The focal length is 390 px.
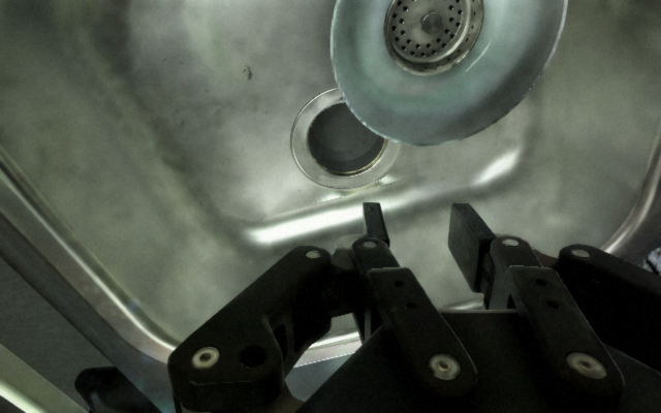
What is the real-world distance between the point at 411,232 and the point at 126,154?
11.50 inches

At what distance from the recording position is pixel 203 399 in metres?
0.077

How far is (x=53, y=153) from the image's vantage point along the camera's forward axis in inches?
10.49

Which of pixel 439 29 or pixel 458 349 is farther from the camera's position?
pixel 439 29

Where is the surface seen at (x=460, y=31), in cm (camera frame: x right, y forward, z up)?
(11.4, 34.5, 15.4)

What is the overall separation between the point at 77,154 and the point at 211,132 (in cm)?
12.4

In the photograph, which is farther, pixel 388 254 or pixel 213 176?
pixel 213 176

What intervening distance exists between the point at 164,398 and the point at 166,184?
8.34 inches

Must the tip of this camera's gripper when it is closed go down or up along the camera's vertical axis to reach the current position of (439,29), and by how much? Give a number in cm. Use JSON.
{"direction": "up", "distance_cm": 15.7}

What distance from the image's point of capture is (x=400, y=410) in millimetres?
70

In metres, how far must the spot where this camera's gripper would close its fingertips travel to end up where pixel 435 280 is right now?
0.223

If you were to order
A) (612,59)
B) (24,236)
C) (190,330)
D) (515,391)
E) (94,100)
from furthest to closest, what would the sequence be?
1. (190,330)
2. (94,100)
3. (612,59)
4. (24,236)
5. (515,391)

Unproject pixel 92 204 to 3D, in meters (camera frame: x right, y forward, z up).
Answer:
(-0.177, 0.292, 0.001)

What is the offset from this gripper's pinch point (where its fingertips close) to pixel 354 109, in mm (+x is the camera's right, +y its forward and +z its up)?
(-16, 146, 86)

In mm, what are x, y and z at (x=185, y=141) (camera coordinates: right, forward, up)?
(-144, 389, 64)

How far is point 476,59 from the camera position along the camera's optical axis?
0.363 m

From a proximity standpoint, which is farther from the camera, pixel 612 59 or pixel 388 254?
pixel 612 59

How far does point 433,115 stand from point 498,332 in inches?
12.06

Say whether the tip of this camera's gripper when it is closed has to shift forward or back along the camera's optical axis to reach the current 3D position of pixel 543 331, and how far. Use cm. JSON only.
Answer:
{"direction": "back", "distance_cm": 9.3}

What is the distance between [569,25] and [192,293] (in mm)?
410

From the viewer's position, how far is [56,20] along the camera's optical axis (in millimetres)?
288

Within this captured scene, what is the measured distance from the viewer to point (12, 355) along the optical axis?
0.263 metres

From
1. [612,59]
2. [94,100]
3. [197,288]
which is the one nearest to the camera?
[612,59]

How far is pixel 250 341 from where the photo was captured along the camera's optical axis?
3.32 inches

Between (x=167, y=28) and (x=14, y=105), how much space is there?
0.136 meters

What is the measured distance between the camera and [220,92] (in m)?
0.366

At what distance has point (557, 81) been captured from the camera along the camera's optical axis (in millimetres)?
356
